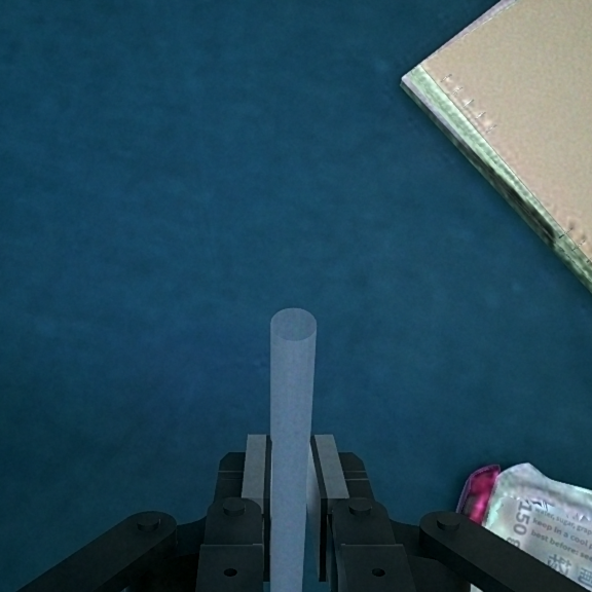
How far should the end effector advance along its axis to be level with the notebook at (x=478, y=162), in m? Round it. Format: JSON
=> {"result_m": 0.34}
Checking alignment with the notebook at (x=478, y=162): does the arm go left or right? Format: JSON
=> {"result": "right"}
